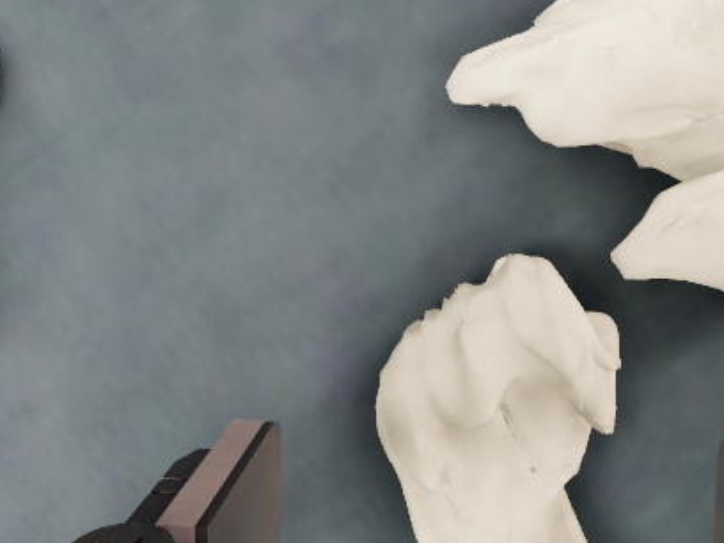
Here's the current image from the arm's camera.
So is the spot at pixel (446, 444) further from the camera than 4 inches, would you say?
yes

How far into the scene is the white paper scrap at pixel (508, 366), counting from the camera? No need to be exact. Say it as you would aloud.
seven inches

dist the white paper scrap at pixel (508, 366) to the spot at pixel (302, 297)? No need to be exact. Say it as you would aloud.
two inches

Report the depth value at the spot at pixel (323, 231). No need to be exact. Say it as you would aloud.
eight inches

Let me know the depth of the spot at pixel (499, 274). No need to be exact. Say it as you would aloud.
seven inches

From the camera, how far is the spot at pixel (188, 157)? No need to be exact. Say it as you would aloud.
eight inches

